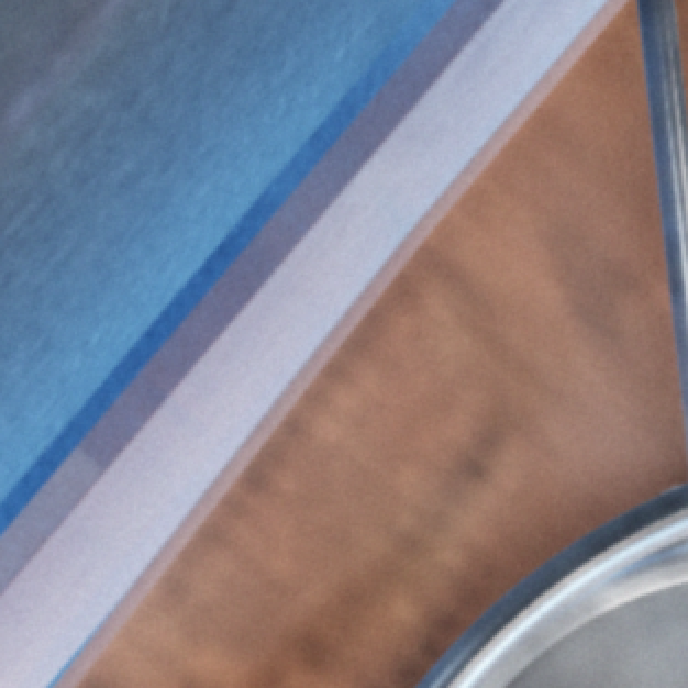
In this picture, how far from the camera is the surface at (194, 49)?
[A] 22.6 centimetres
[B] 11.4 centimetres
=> A
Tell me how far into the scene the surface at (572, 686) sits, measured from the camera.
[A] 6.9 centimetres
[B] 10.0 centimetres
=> B
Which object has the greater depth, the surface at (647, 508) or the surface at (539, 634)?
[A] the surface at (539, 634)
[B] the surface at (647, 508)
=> A
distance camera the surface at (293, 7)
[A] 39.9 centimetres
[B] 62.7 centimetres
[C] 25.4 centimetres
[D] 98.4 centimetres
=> C
